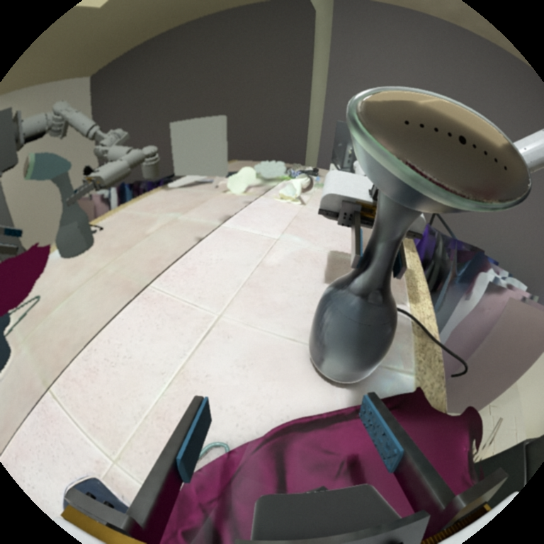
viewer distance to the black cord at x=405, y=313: 35 centimetres
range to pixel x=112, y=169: 24 centimetres
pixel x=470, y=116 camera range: 7 centimetres
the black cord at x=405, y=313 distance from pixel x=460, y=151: 33 centimetres
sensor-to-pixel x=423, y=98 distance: 8 centimetres
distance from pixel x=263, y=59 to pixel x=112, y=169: 58 centimetres
